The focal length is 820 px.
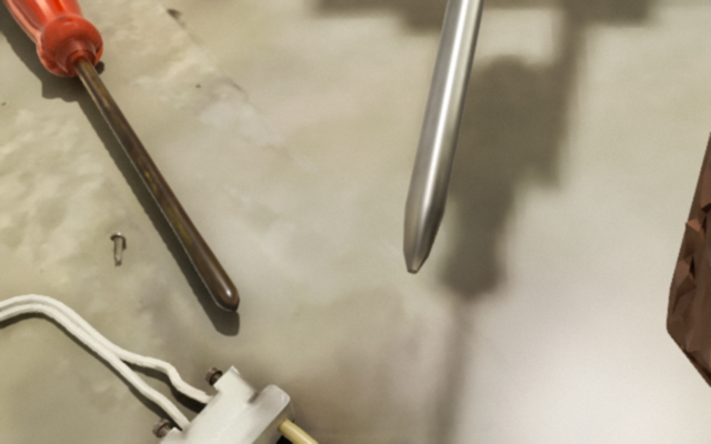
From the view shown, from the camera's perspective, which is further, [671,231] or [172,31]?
[172,31]

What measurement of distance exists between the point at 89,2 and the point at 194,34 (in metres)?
0.060

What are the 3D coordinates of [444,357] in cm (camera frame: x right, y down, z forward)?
(2.5, 3.8, 23.2)

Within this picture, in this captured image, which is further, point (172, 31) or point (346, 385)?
point (172, 31)

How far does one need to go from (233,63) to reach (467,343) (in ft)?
0.506

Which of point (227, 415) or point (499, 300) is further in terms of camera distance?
point (499, 300)

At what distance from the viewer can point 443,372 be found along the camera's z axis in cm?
22.9

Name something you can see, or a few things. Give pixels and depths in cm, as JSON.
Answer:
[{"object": "white cable", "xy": [70, 322], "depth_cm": 25.4}, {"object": "red screwdriver", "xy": [81, 51], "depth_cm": 31.4}]

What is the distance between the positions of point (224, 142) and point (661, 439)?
174 millimetres

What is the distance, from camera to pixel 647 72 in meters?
0.289

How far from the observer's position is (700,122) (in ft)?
0.891

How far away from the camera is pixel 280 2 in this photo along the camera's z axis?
1.127 feet

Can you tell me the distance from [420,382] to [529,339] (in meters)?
0.033

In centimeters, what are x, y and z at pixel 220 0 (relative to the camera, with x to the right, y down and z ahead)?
(-5.7, -9.4, 35.0)

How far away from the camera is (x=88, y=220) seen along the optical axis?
283 millimetres

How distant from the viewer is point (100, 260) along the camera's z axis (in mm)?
272

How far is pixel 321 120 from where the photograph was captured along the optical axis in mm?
297

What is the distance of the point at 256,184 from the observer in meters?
0.282
